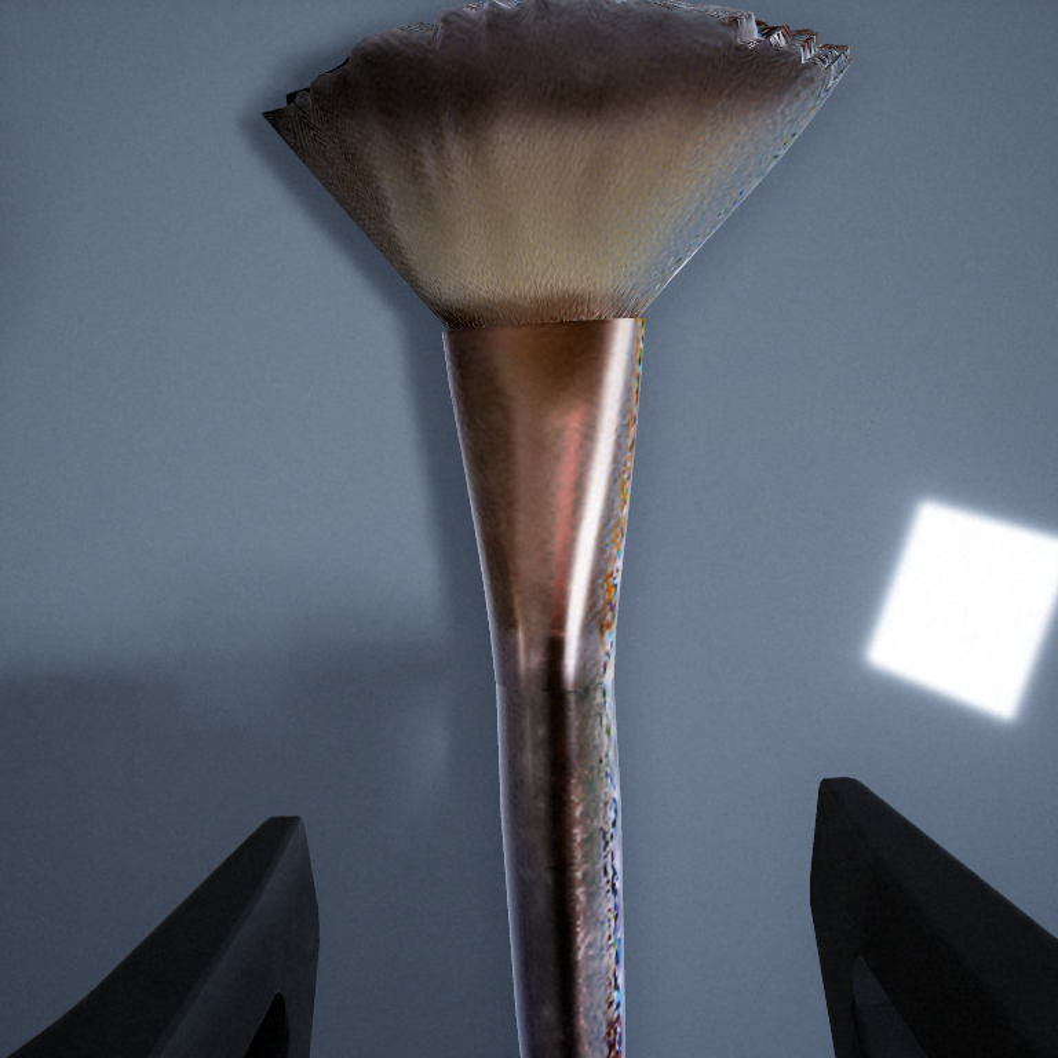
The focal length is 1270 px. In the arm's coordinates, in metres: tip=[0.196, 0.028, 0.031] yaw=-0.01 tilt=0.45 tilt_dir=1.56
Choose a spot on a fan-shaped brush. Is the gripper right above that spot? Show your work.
Fan-shaped brush: pixel (543, 254)
Where the gripper would land: (556, 758)
Offset right in the image ≈ 0.000 m
Offset up in the image ≈ 0.058 m
Image right, in the arm's axes = (cos(yaw), sin(yaw)) = (cos(-0.01), sin(-0.01)) = (1.000, -0.010)
Image up, in the arm's axes = (-sin(yaw), cos(yaw)) = (0.010, 1.000)
Move = offset right × image right + offset up × image up = 0.000 × (1.000, -0.010) + 0.058 × (0.010, 1.000) = (0.001, 0.058) m
Goal = tip + move = (0.196, 0.028) + (0.001, 0.058) = (0.197, 0.086) m
Distance to move = √(0.001² + 0.058²) = 0.058 m
Lined up (within 0.02 m)? 0.058 ≥ 0.02, so no
